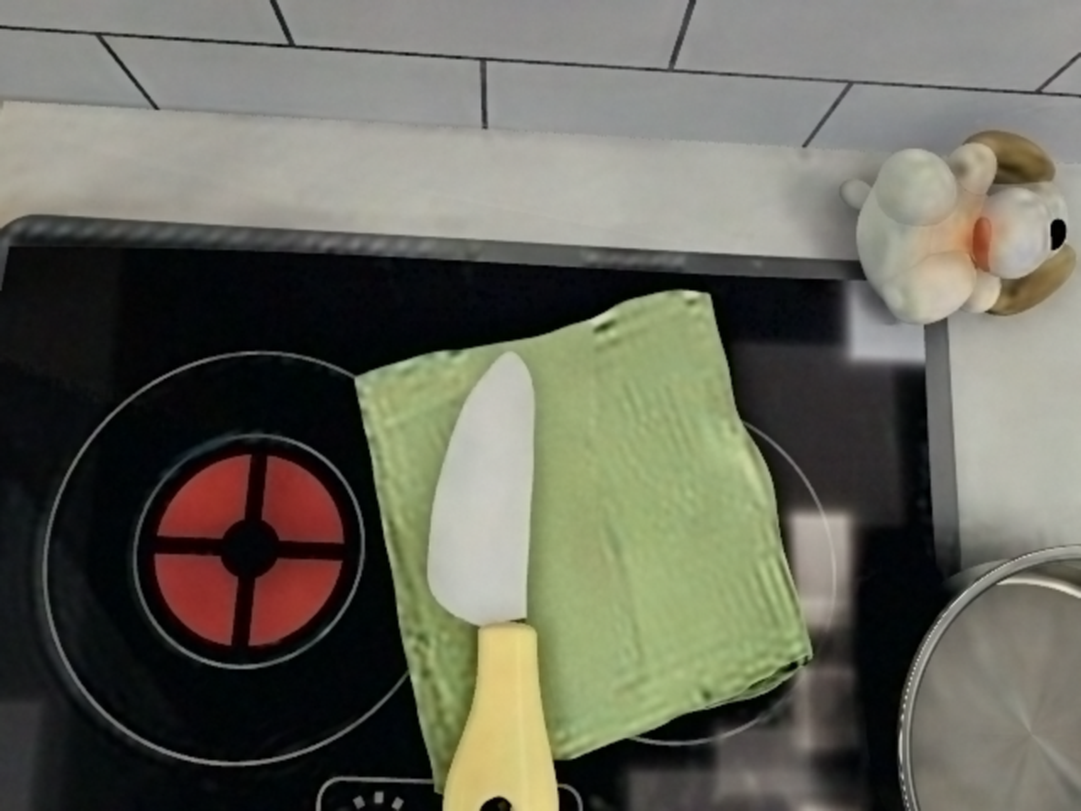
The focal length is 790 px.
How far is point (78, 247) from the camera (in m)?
0.225
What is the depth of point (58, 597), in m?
0.208
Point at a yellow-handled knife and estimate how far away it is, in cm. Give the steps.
Location: (477, 478)
Opposite edges: (475, 385), (499, 795)
Apparent span = sqrt((499 - 475)**2 + (795 - 385)**2) = 411 px
True span ~ 10.0 cm
Depth = focal length * true span / apparent span = 790 * 10.0 / 411 = 19.2 cm
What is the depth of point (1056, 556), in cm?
19.0
